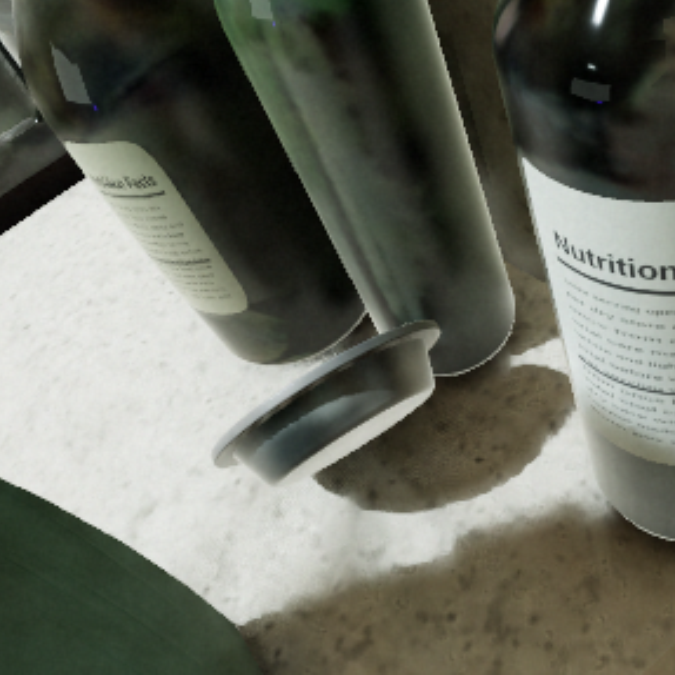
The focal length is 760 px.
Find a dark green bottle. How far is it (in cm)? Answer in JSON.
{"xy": [403, 238], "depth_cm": 28.2}
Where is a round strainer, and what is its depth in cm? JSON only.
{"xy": [351, 412], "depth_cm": 25.7}
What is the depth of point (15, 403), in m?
0.41
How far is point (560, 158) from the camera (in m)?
0.16
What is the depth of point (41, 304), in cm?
46.2
